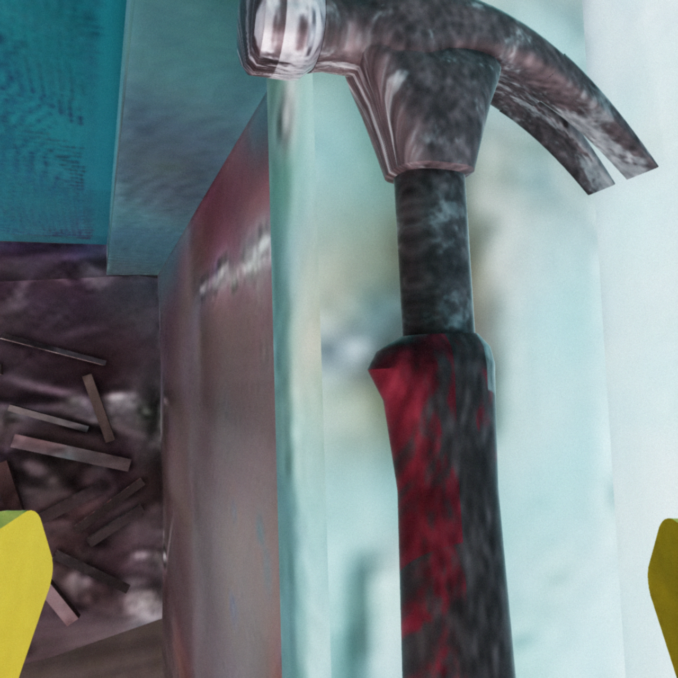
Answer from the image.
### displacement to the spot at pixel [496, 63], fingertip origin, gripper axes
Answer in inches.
Move 1.7 in right, 2.6 in up and 4.9 in forward.

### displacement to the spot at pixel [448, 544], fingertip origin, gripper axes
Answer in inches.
Move 1.0 in right, 1.9 in down and 1.8 in forward.

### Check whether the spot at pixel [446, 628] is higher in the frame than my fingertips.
No.

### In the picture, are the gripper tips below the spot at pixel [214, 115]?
Yes.

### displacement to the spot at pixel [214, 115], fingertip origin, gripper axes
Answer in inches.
Move 3.4 in left, 1.3 in up and 12.4 in forward.

